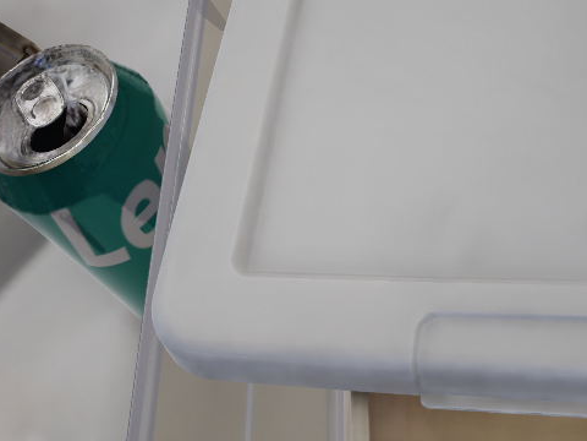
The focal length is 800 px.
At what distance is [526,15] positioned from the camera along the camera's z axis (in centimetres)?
22.9

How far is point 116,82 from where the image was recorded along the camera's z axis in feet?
0.890

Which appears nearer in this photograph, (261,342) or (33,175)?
(261,342)

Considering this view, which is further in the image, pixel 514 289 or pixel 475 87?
pixel 475 87

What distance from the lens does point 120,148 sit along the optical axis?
0.270 m

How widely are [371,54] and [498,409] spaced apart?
0.364 ft

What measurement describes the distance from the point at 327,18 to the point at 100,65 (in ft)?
0.274

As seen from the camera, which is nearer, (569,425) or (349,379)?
(349,379)

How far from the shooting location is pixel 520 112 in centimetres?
21.1

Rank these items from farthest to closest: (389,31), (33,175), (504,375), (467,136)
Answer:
(33,175) → (389,31) → (467,136) → (504,375)

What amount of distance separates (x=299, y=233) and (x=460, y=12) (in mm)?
85

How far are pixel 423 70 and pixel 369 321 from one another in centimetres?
8.1

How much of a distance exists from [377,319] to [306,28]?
0.348 ft

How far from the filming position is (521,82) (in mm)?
217

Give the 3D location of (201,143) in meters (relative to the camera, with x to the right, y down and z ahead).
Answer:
(-0.026, -0.022, 0.231)

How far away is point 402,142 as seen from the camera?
216 mm

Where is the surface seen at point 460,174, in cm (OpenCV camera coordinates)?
(4.3, -1.2, 20.6)

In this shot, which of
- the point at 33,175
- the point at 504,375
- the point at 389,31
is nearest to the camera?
the point at 504,375

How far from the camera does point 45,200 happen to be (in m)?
0.270

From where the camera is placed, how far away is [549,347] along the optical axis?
17.2cm

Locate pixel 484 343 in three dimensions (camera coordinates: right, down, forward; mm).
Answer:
(42, 27, 176)

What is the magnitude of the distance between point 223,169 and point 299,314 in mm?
52

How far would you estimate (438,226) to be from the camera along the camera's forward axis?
7.85 inches
